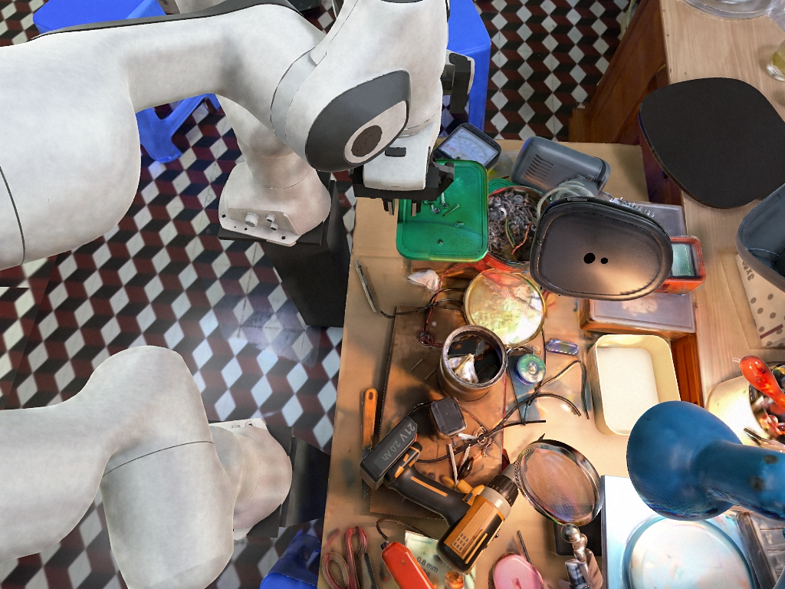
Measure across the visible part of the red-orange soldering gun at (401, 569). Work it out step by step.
Physical size ≈ 4.0 cm
Endpoints: (392, 576), (416, 560)
Size in the image = √((416 - 392)² + (576 - 560)²) = 29 px
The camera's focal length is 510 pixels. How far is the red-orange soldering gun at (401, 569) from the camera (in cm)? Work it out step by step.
Depth = focal length × physical size / size in the image = 510 × 4.0 / 29 = 70.3 cm
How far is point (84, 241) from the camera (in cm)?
29.4
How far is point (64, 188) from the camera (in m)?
0.257
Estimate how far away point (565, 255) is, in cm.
65.5
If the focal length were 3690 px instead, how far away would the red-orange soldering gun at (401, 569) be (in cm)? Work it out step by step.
Depth = focal length × physical size / size in the image = 3690 × 4.0 / 29 = 509.0 cm
